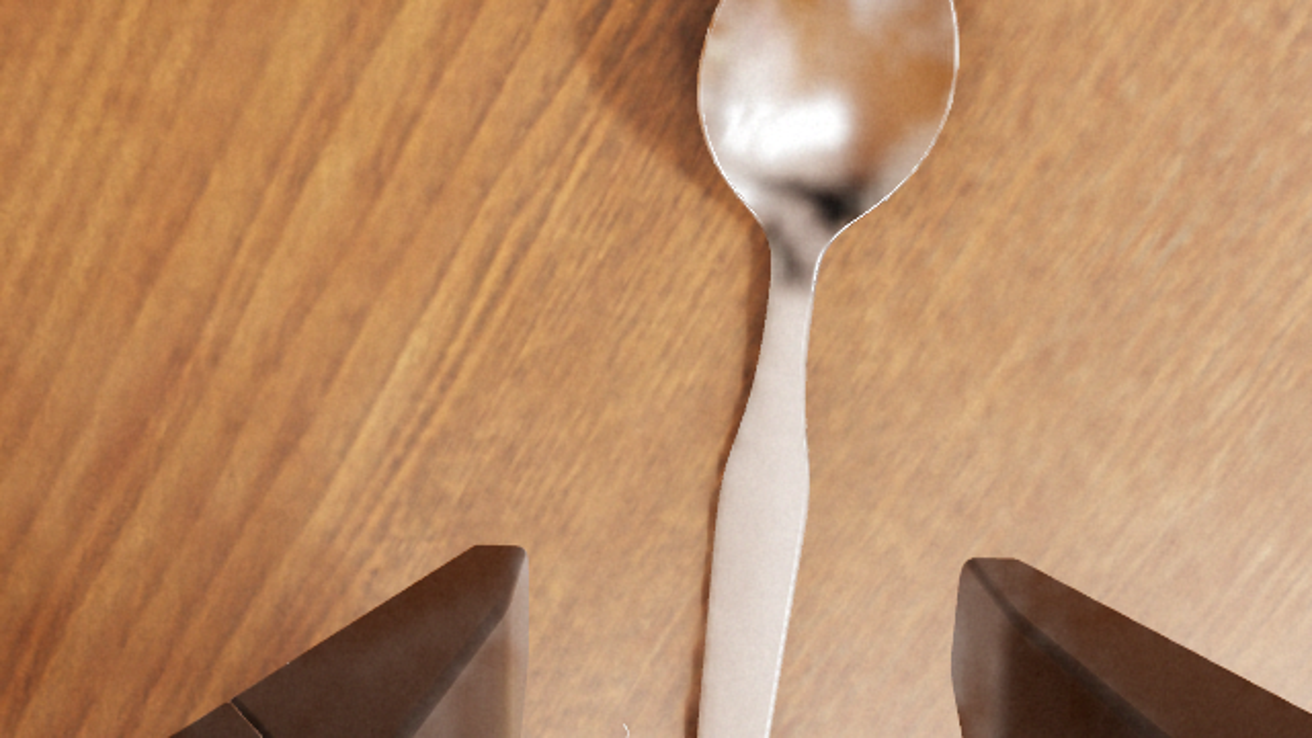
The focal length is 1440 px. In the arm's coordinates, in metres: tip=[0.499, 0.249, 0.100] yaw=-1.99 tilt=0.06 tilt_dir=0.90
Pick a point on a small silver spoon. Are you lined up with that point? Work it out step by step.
Small silver spoon: at (823, 128)
Spot straight below the gripper: (741, 361)
Offset right in the picture ≈ 0.008 m
Offset up in the picture ≈ 0.029 m
Picture right, in the arm's axes = (cos(yaw), sin(yaw)) = (cos(-1.99), sin(-1.99)) = (-0.407, -0.913)
Picture up, in the arm's axes = (-sin(yaw), cos(yaw)) = (0.913, -0.407)
Move = offset right × picture right + offset up × picture up = 0.008 × (-0.407, -0.913) + 0.029 × (0.913, -0.407) = (0.023, -0.019) m
Goal = tip + move = (0.499, 0.249) + (0.023, -0.019) = (0.522, 0.230) m
Length of the move = √(0.023² + (-0.019)²) = 0.030 m
Lined up (within 0.02 m)? 0.030 ≥ 0.02, so no
